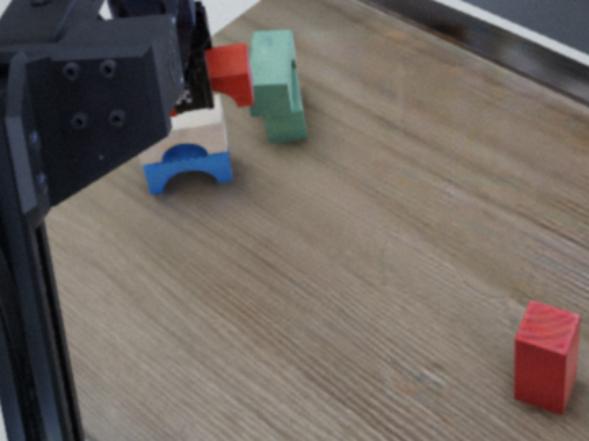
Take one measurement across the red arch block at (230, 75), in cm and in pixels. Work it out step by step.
Actual size ≈ 3.6 cm
Edge pixels: (226, 46), (235, 101)
Size in pixels = sqrt((235 - 226)^2 + (101 - 46)^2) = 56 px
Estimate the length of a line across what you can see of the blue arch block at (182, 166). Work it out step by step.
Actual size ≈ 6.0 cm
Edge pixels: (145, 173), (230, 158)
Size in pixels = sqrt((230 - 145)^2 + (173 - 158)^2) = 86 px
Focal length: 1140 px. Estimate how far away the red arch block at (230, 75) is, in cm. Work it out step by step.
Depth = focal length * actual size / size in pixels = 1140 * 3.6 / 56 = 73.3 cm
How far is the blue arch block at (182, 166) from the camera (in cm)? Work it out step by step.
Depth = focal length * actual size / size in pixels = 1140 * 6.0 / 86 = 79.5 cm
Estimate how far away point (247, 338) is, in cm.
71.1
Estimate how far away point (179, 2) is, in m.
0.67
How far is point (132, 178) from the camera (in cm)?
82.9
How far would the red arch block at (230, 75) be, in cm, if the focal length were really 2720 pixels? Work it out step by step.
Depth = focal length * actual size / size in pixels = 2720 * 3.6 / 56 = 174.9 cm
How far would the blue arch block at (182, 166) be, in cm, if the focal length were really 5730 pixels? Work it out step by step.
Depth = focal length * actual size / size in pixels = 5730 * 6.0 / 86 = 399.8 cm
